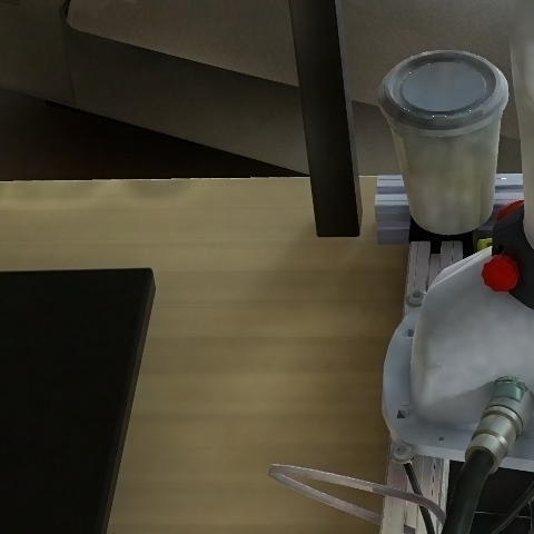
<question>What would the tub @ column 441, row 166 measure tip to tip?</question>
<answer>I'd guess 0.13 m.</answer>
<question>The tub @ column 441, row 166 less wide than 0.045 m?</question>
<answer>No</answer>
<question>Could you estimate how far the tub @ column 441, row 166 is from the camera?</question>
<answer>1.86 m, roughly.</answer>
